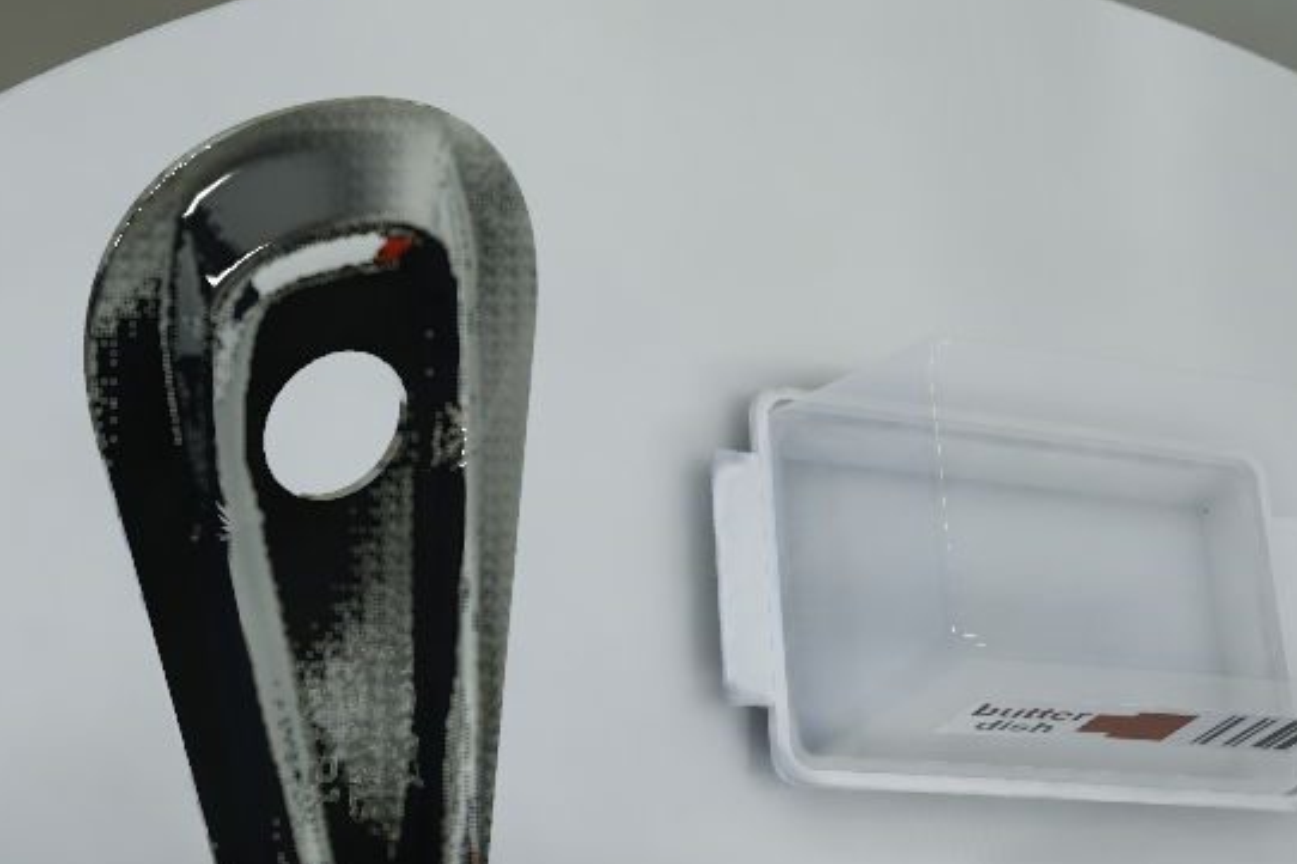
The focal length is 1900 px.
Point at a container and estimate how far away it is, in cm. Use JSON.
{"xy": [1235, 640], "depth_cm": 41.5}
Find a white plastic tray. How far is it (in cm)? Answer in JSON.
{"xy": [754, 678], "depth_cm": 44.1}
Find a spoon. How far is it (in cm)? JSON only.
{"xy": [381, 633], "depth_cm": 12.4}
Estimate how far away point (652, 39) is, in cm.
51.4
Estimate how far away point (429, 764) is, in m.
0.131
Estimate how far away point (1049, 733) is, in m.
0.435
